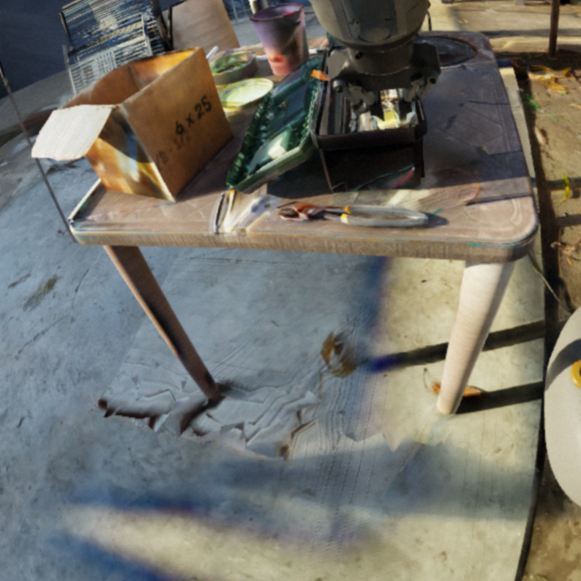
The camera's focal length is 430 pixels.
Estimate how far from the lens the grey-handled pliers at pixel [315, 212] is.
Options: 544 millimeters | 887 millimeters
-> 544 millimeters
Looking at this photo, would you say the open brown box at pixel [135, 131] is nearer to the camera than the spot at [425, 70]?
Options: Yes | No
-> No
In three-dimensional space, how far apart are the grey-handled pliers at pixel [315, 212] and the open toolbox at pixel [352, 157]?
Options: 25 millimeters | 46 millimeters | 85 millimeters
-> 85 millimeters
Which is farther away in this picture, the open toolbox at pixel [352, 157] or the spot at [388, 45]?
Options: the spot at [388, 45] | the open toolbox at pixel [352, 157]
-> the open toolbox at pixel [352, 157]
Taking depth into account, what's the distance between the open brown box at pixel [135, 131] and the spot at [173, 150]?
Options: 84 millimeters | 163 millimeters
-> 84 millimeters
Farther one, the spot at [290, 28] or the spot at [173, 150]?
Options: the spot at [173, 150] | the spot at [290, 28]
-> the spot at [290, 28]
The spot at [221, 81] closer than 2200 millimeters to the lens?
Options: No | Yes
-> Yes
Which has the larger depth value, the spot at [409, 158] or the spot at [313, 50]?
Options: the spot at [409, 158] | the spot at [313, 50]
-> the spot at [313, 50]
